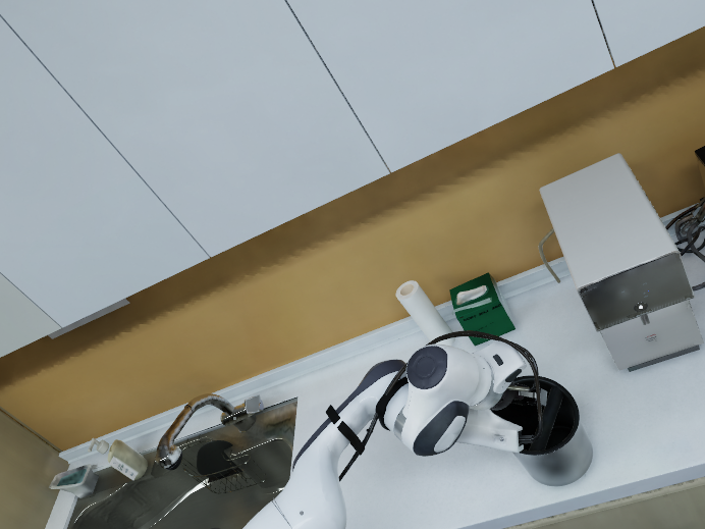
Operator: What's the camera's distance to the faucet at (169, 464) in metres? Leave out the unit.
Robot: 1.69
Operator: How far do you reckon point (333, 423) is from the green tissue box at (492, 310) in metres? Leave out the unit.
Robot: 0.71
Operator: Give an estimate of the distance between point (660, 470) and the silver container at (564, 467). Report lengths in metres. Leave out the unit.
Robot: 0.17
